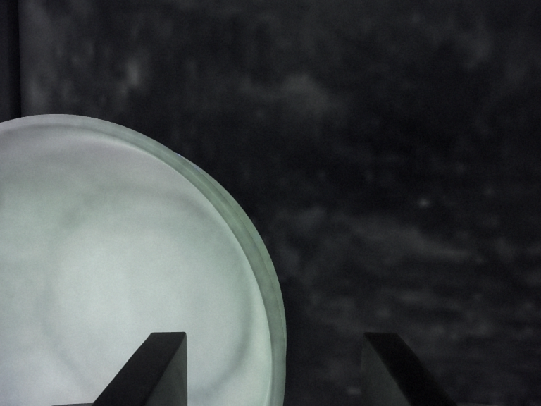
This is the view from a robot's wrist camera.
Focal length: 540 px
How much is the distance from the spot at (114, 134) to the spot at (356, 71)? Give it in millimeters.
76 mm.
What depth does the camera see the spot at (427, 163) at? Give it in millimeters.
158 mm.
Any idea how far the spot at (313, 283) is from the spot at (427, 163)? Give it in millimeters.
51 mm.
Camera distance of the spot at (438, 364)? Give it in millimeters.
162 mm.
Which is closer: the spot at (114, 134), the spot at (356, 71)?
The spot at (114, 134).
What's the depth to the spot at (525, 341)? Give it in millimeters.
156 mm.
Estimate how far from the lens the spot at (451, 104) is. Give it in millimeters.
156 mm.
